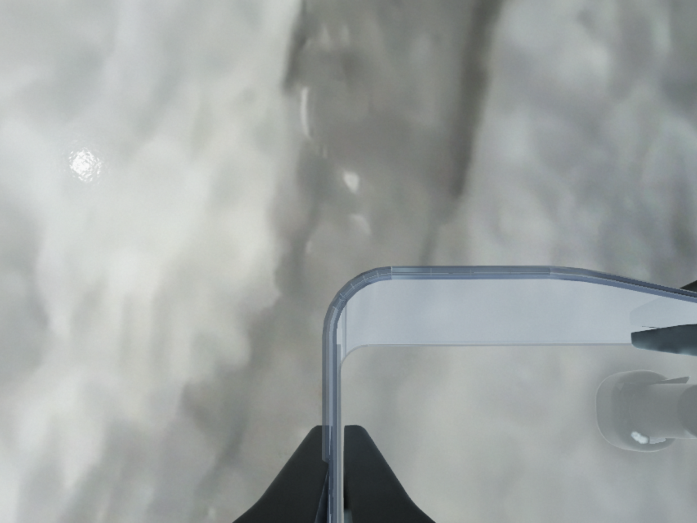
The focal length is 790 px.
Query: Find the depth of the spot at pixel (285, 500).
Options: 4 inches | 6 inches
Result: 4 inches
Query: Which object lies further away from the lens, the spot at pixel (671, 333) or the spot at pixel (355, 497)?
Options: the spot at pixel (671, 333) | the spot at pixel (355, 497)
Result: the spot at pixel (671, 333)
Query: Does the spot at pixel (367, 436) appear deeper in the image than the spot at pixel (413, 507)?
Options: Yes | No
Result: Yes
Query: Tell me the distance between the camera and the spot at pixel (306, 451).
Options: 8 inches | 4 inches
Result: 4 inches
